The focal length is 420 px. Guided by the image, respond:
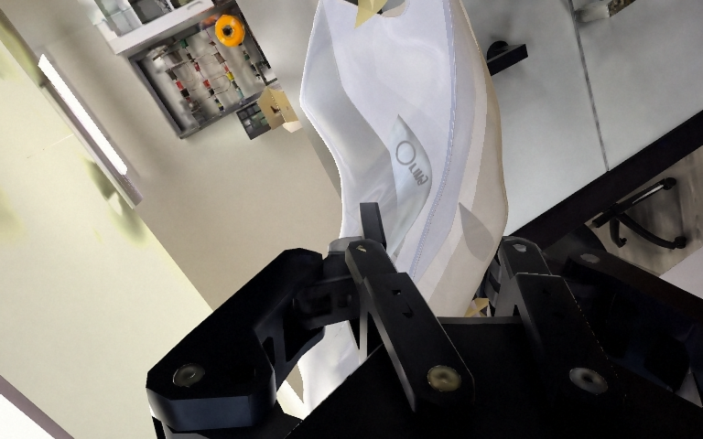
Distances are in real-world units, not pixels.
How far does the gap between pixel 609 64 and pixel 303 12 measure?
291 mm

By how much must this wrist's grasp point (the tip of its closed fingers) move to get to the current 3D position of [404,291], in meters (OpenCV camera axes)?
(-0.014, 0.015, -0.075)

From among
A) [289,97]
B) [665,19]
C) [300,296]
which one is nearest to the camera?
[300,296]

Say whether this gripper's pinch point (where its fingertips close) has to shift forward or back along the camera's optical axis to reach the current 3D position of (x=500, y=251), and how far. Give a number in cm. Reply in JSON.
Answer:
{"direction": "back", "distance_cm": 4.6}

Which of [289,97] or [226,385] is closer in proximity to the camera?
[226,385]

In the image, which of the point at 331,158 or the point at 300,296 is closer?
the point at 300,296

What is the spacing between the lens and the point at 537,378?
0.270ft

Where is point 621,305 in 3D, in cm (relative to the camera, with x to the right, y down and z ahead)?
(7.6, 2.4, 11.8)

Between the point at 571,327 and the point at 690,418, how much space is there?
23 millimetres

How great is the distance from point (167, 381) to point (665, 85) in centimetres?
52.4

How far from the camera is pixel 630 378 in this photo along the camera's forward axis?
0.08 metres

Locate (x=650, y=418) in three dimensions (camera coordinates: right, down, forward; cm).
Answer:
(5.3, 3.5, 7.3)

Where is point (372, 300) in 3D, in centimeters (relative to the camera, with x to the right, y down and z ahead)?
(0.5, 1.9, 9.6)

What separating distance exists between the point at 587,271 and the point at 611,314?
0.053ft

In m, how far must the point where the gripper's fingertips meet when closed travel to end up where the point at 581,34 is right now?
0.32

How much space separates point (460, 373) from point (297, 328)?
0.199 feet

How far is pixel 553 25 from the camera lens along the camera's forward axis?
366mm

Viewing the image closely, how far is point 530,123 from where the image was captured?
38.8cm

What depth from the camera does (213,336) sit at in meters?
0.09

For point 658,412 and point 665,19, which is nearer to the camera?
point 658,412

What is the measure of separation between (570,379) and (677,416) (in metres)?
0.02

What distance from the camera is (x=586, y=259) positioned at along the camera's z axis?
0.397 ft

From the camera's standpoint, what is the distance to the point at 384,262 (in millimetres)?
117

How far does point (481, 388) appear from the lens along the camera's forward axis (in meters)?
0.08

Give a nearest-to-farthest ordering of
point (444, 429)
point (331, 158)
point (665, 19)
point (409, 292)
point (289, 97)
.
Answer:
point (444, 429), point (409, 292), point (665, 19), point (331, 158), point (289, 97)

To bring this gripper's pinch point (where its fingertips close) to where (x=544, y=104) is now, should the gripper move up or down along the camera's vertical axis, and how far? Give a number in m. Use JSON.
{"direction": "up", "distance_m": 0.108}

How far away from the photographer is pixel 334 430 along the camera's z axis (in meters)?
0.07
